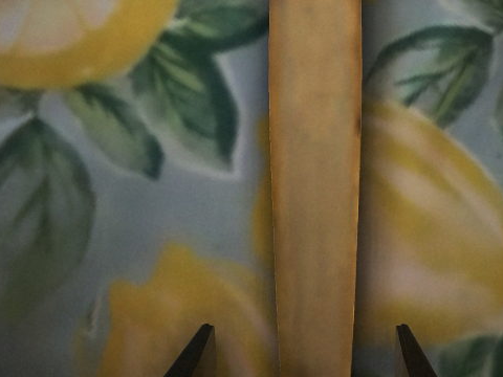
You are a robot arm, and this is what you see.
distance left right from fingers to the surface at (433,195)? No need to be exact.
Right 0.04 m
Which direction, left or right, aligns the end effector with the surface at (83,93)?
Left
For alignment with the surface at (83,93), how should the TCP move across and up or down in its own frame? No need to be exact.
Left 0.07 m / up 0.06 m
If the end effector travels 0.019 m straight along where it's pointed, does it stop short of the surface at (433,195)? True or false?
True
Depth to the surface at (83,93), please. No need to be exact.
0.16 m
